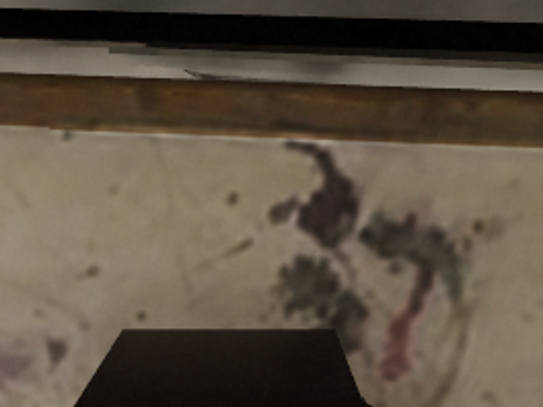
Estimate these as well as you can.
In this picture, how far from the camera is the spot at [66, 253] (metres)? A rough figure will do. 0.15m
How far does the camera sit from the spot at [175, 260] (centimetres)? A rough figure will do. 15cm
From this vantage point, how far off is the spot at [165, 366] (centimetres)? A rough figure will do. 10cm
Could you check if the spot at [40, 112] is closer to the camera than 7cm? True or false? False
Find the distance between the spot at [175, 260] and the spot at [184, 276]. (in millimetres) 5mm
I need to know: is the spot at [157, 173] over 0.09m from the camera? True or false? True
